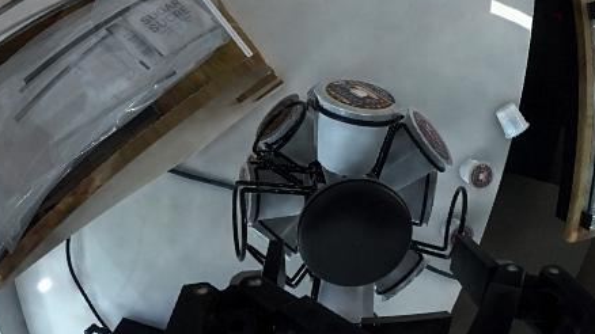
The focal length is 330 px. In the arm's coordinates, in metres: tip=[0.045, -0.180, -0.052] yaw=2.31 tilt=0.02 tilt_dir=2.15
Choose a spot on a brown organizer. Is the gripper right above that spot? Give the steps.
Brown organizer: at (220, 80)
Going straight down, the gripper lands at: (365, 239)
Gap right in the image: about -0.075 m
Gap up in the image: about 0.085 m
Image right, in the arm's axes = (cos(yaw), sin(yaw)) = (cos(2.31), sin(2.31)) = (-0.674, 0.739)
Image up, in the arm's axes = (-sin(yaw), cos(yaw)) = (-0.739, -0.674)
Move = gap right * image right + gap up * image up = -0.075 * (-0.674, 0.739) + 0.085 * (-0.739, -0.674) = (-0.012, -0.113) m
New position = tip + move = (0.045, -0.180) + (-0.012, -0.113) = (0.033, -0.293) m
Length of the move = sqrt((-0.012)^2 + (-0.113)^2) = 0.114 m
Lined up (within 0.02 m)? 0.114 >= 0.02, so no
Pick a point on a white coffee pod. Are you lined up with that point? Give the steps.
White coffee pod: at (510, 113)
Going straight down, the gripper lands at: (365, 239)
Gap right in the image: about 0.304 m
Gap up in the image: about 0.064 m
Image right, in the arm's axes = (cos(yaw), sin(yaw)) = (cos(2.31), sin(2.31)) = (-0.674, 0.739)
Image up, in the arm's axes = (-sin(yaw), cos(yaw)) = (-0.739, -0.674)
Move = gap right * image right + gap up * image up = 0.304 * (-0.674, 0.739) + 0.064 * (-0.739, -0.674) = (-0.252, 0.182) m
New position = tip + move = (0.045, -0.180) + (-0.252, 0.182) = (-0.207, 0.002) m
Length of the move = sqrt((-0.252)^2 + 0.182^2) = 0.311 m
Lined up (within 0.02 m)? 0.311 >= 0.02, so no
